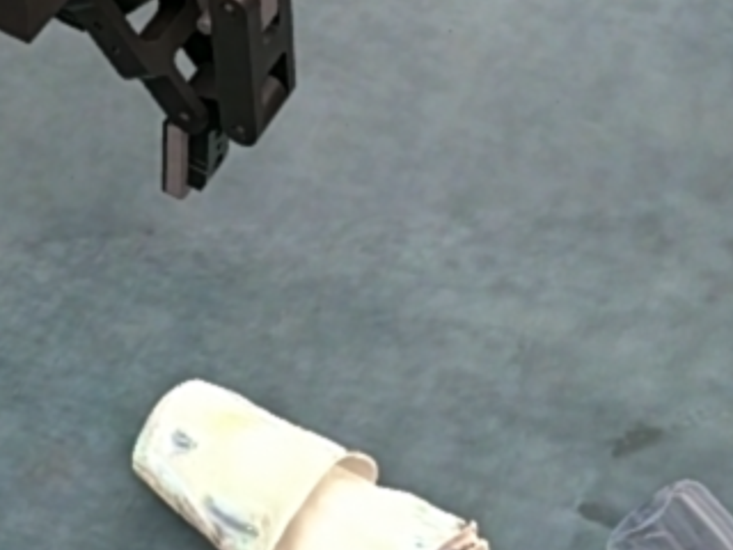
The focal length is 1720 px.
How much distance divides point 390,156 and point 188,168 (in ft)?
1.206

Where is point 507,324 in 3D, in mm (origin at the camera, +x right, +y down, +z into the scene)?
(70, 24, 853)

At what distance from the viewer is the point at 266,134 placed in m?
0.901

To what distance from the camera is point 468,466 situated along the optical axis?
0.812m

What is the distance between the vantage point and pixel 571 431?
0.825 meters

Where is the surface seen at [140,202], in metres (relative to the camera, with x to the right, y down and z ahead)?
(-0.113, -0.036, 0.874)

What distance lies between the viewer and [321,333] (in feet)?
2.767

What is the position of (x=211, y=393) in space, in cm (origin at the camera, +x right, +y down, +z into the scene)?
(-6.8, 5.2, 76.5)

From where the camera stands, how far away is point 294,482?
72.5 cm

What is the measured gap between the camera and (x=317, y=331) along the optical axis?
33.23 inches

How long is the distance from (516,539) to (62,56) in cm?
35.1

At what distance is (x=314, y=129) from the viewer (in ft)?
2.968

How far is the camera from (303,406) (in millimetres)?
822

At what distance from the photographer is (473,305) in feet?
2.813

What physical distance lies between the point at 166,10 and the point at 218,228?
364mm
